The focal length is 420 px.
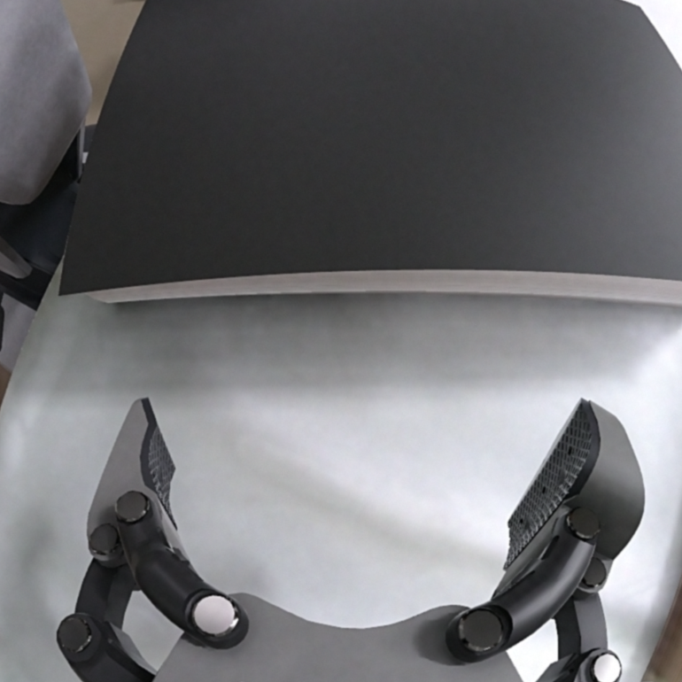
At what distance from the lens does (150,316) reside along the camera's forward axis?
227 millimetres

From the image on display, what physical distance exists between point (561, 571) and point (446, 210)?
0.465 feet

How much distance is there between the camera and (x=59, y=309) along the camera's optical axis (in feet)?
0.753

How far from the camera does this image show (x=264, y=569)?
19.7 centimetres

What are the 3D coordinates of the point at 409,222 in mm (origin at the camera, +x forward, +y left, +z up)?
(165, -28, 48)

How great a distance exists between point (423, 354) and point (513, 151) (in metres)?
0.112

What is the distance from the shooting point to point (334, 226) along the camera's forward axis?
0.543 ft

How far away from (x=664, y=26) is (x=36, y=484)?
2.407 feet

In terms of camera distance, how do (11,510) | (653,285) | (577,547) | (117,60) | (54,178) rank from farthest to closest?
(117,60)
(54,178)
(11,510)
(653,285)
(577,547)

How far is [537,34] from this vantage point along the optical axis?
194 mm

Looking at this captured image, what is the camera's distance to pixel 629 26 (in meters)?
0.203

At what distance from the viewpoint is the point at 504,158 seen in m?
0.172

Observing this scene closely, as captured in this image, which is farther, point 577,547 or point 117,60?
point 117,60

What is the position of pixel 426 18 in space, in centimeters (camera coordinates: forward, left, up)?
(19.5, -5.0, 18.9)

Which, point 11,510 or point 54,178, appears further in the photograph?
point 54,178

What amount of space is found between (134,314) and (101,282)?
6.7 centimetres

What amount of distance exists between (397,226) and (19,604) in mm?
328

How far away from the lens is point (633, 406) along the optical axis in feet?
0.691

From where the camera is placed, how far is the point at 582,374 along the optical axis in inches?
8.48

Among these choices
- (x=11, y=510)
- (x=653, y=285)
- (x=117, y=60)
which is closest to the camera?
(x=653, y=285)

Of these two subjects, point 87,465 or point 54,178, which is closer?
point 87,465

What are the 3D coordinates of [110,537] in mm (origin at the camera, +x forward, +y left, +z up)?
(78, 52, -43)

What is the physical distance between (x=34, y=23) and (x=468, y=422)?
1.306 feet
